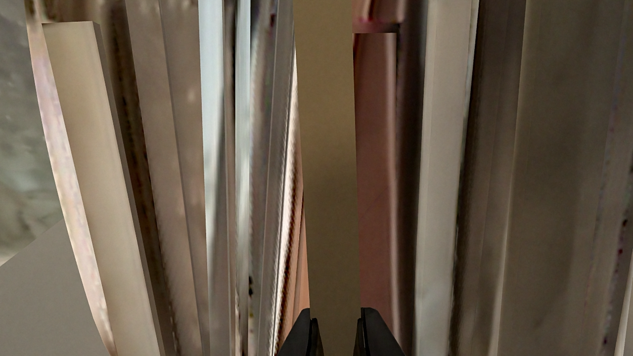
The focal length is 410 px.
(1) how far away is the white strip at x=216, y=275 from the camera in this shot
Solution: 0.183 metres
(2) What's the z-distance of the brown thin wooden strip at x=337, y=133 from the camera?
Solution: 0.081 metres
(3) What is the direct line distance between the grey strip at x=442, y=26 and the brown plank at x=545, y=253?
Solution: 0.124 metres
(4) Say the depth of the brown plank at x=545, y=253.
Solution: 0.204 metres
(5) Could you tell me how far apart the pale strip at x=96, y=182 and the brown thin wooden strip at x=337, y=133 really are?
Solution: 0.153 metres
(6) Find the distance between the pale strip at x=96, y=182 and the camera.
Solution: 0.190 metres
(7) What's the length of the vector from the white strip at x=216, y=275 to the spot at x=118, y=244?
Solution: 0.055 metres
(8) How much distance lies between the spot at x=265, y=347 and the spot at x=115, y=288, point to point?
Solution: 0.087 metres
